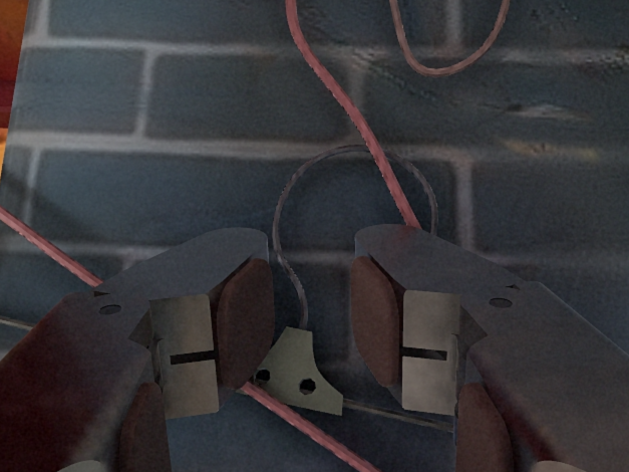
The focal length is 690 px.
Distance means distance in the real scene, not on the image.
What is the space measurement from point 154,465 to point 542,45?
197 mm

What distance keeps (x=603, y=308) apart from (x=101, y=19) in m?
0.202

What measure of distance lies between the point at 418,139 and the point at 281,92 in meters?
0.051

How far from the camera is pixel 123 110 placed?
242 millimetres

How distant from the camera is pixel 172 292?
0.163 metres

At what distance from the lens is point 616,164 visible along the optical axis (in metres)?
0.234

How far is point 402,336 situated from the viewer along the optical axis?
6.49 inches

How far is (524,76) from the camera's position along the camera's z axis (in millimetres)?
243

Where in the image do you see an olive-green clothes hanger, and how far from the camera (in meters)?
[284, 383], 0.207 meters

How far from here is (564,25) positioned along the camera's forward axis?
9.77 inches

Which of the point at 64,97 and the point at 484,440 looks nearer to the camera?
the point at 484,440

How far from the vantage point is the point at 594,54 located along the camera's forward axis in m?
0.245

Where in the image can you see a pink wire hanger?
(357,122)

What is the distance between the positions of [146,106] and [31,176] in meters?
0.046

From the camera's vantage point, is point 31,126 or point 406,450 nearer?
point 406,450

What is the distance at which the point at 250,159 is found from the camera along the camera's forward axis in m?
0.236

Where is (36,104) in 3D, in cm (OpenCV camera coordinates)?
(-9.9, -4.6, 24.3)

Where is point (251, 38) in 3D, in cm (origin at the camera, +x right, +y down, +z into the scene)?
(-2.3, -7.2, 24.9)

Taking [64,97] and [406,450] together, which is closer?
[406,450]
